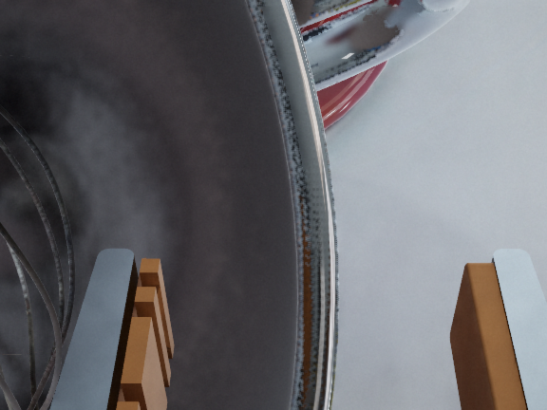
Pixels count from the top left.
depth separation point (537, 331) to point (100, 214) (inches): 7.5
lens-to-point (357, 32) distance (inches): 9.1
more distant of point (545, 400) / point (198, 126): point (198, 126)
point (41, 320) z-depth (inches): 11.0
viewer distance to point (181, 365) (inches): 10.1
